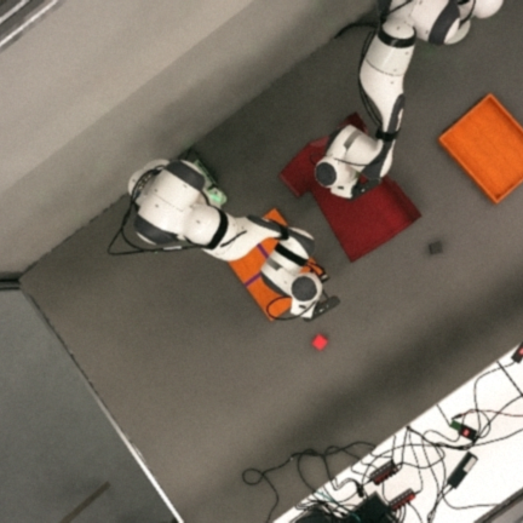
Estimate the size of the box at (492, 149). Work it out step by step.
Physical span ~ 29.0 cm
Opposite edges: (463, 116), (522, 181)
Span in pixels = sqrt((522 - 463)**2 + (181 - 116)**2) = 88 px
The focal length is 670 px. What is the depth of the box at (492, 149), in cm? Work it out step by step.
Distance = focal length * physical span / span in pixels = 670 * 29.0 / 88 = 220.8 cm
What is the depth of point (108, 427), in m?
3.08
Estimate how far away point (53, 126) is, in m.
1.59
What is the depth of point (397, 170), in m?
2.26
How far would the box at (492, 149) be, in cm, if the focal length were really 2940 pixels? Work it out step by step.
Distance = focal length * physical span / span in pixels = 2940 * 29.0 / 88 = 968.9 cm
